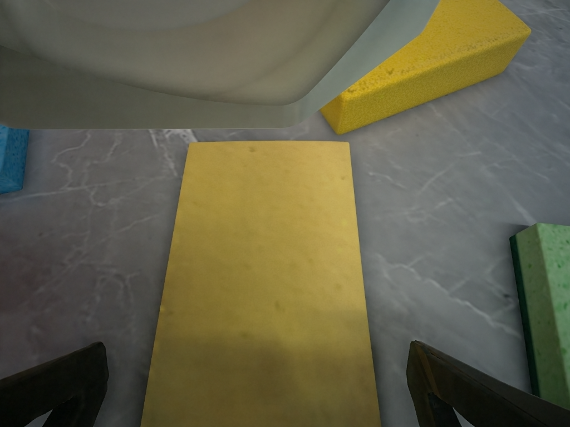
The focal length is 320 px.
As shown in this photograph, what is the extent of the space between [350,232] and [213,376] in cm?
6.7

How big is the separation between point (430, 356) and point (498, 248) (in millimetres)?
80

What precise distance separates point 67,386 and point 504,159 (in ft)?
0.64

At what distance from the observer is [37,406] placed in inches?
2.80

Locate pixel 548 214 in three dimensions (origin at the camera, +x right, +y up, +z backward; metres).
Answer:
(0.119, 0.000, -0.146)

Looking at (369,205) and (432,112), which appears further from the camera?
(432,112)

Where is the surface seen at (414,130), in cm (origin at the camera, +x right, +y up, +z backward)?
(6.7, 4.3, -16.6)

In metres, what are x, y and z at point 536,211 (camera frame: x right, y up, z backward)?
(0.115, 0.001, -0.146)

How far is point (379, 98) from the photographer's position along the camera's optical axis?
150mm

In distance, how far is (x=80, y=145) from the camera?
6.38 inches

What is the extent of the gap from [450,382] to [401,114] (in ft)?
0.45

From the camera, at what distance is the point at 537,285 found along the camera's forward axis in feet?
0.39

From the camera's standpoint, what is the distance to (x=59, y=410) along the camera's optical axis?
0.282 feet

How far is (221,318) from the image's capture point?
10.6 cm

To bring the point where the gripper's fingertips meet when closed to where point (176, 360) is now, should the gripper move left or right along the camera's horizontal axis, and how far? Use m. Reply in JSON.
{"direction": "left", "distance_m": 0.026}

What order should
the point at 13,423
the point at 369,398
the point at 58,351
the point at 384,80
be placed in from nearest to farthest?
the point at 13,423, the point at 369,398, the point at 58,351, the point at 384,80

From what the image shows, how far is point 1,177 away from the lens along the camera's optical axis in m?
0.14

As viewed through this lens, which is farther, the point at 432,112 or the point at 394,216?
the point at 432,112

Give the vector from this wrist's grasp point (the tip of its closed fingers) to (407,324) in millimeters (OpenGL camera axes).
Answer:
(56, 3, -25)

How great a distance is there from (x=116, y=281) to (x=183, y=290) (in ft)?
0.13

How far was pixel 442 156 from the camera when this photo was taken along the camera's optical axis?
0.16 metres

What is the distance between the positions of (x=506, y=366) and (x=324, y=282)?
76mm

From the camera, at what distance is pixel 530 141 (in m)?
0.16

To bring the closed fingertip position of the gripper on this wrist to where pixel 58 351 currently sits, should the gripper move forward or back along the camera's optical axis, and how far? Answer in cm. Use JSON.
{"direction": "forward", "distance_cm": 2.1}

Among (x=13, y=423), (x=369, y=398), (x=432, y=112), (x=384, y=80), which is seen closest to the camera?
(x=13, y=423)

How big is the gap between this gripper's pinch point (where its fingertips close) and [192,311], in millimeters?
28

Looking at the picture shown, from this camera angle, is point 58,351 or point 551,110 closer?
point 58,351
